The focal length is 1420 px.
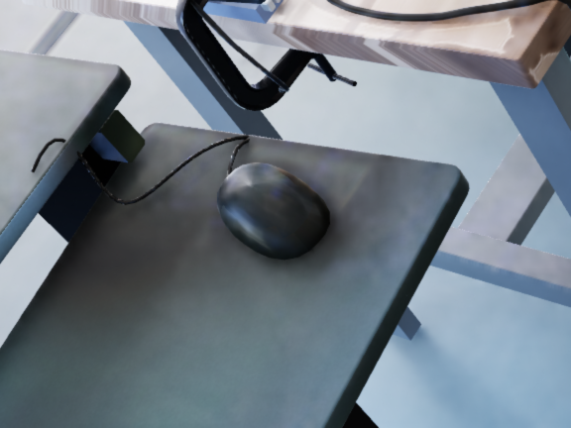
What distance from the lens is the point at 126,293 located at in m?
1.115

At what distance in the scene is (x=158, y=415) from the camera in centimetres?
101.3

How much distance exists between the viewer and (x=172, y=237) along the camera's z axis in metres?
1.130

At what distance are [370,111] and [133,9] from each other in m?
1.033

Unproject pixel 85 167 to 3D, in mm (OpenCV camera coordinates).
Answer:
(-171, -39, 1210)

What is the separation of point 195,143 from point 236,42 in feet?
5.613

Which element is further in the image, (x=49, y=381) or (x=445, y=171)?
(x=49, y=381)

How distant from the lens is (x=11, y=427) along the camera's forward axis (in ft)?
3.562

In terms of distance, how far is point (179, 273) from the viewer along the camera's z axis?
109.7 cm

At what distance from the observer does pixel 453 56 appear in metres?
1.218

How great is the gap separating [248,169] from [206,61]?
0.359 metres

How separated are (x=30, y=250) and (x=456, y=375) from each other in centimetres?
106.4

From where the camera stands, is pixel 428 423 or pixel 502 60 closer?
pixel 502 60

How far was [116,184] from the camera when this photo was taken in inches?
47.76

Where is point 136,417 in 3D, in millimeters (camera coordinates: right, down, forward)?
(-108, 147, 1023)

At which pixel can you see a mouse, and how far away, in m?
[277, 203], 1.041 m

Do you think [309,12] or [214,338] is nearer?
[214,338]

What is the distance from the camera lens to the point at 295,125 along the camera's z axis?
2.612m
